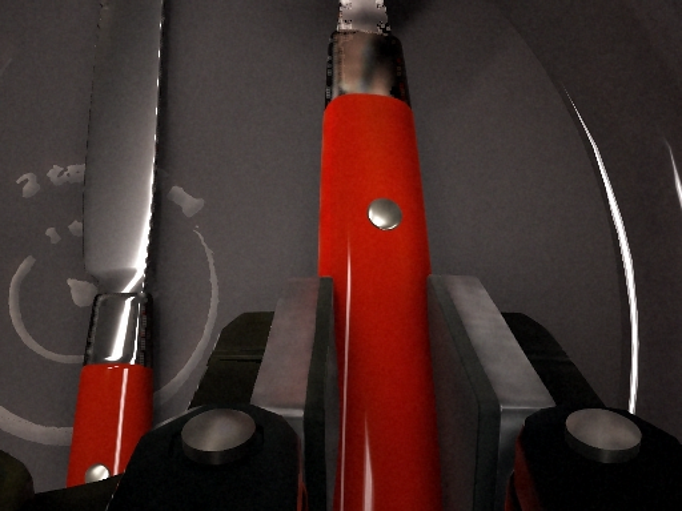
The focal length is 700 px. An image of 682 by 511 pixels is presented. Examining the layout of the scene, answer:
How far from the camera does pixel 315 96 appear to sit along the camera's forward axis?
0.522 feet

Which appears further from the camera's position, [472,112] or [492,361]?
[472,112]

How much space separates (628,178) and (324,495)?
119mm

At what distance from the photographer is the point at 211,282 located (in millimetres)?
147

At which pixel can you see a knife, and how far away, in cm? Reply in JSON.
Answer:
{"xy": [128, 309], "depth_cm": 13.7}

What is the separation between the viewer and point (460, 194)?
154 millimetres

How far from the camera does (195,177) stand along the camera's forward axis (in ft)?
0.50

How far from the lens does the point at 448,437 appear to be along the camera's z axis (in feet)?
0.25

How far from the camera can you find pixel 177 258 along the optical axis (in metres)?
0.15

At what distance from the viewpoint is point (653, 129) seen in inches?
6.03

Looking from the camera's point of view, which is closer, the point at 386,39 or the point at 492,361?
the point at 492,361

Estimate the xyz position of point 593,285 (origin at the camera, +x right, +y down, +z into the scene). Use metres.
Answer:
(0.053, 0.006, 0.149)

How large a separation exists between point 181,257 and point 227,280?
0.01 meters

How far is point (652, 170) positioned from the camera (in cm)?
15.2

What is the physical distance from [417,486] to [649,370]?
0.08 m

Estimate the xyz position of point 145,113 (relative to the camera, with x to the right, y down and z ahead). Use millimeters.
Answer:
(-42, -31, 152)

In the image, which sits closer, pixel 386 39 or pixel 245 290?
pixel 386 39
